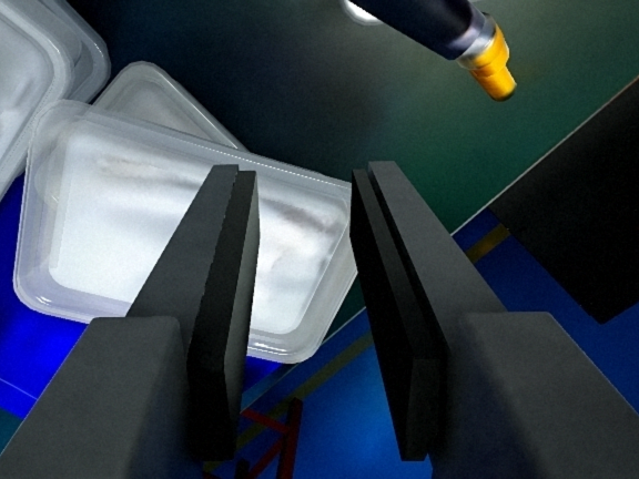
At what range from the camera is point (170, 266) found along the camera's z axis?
50 millimetres

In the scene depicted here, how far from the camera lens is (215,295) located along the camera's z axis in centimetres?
4.6

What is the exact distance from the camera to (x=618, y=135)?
2.499 ft

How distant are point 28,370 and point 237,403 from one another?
0.491 m

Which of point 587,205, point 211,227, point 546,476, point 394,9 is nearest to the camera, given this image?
point 546,476

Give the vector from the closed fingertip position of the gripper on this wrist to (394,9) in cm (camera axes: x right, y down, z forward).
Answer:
(3.1, -8.3, 11.0)

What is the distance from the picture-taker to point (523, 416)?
2.9 centimetres

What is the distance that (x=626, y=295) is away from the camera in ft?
2.958

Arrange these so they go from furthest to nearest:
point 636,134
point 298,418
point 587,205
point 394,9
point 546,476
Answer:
point 298,418, point 587,205, point 636,134, point 394,9, point 546,476

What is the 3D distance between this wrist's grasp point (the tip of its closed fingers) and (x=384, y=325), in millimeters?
34

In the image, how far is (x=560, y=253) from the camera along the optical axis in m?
0.854

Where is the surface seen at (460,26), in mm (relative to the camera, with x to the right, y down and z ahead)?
(55, -84, 198)

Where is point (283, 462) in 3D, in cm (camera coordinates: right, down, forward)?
(-9.7, 59.2, 129.4)

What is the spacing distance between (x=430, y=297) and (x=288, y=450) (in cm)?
140.7

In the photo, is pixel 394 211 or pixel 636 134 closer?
pixel 394 211

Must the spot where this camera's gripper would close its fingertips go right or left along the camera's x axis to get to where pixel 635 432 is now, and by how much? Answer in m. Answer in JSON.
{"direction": "right", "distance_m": 0.020}

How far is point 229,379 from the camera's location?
0.042 metres

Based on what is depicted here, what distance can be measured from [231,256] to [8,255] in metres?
0.414

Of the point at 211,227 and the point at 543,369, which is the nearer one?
the point at 543,369

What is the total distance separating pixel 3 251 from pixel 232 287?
418 mm

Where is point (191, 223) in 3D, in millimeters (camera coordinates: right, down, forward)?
(-16, -2, 59)

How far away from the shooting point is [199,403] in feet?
0.132

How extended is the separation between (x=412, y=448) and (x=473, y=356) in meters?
0.014

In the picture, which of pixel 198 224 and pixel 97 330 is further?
pixel 198 224

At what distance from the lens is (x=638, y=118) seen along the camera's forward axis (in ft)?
2.463

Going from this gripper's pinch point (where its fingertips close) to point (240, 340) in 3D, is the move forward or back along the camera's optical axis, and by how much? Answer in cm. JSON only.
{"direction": "back", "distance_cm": 3.1}

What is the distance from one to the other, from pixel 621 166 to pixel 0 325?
0.850m
